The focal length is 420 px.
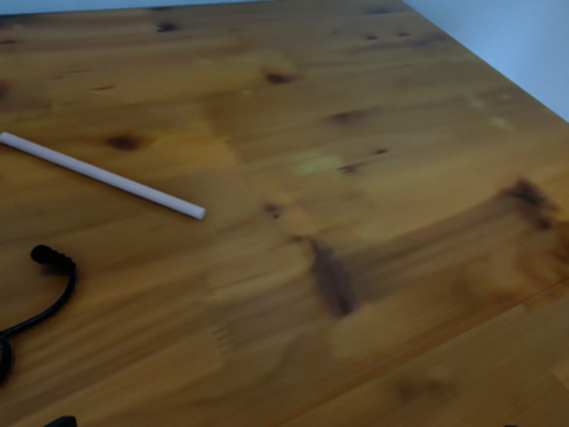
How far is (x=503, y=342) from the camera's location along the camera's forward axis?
0.246 metres

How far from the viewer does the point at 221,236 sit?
0.266 metres

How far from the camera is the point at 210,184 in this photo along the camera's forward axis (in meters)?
0.294

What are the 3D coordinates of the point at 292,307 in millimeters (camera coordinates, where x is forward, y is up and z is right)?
(240, -53, 5)

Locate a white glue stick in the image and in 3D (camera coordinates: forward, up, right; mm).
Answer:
(171, 204), at (270, 6, -72)

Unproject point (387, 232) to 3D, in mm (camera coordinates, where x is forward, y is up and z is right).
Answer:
(289, -13, 70)

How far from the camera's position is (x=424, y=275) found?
0.884ft

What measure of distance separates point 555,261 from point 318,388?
7.77 inches

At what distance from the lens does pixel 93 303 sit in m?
0.223

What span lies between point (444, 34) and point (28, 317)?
527 millimetres

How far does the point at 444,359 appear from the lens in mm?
233

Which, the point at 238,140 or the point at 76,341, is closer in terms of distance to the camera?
the point at 76,341

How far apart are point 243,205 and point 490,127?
25.8cm

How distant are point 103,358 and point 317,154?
20.7 centimetres

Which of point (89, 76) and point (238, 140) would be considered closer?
point (238, 140)

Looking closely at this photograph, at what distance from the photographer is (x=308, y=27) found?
47.9cm

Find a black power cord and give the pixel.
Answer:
(42,254)

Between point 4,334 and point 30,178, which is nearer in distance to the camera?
point 4,334

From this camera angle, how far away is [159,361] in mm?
209
